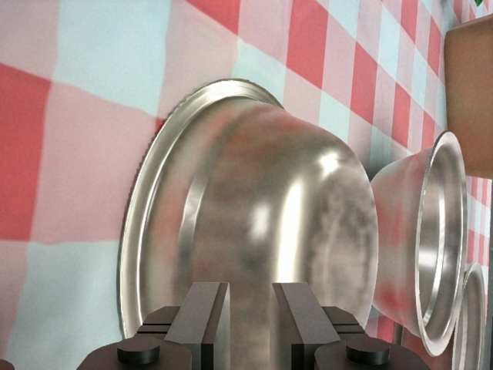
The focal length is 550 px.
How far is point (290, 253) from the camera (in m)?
0.161
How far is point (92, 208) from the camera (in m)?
0.151
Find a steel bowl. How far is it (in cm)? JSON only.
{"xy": [434, 225], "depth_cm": 38.5}
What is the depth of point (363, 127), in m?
0.332
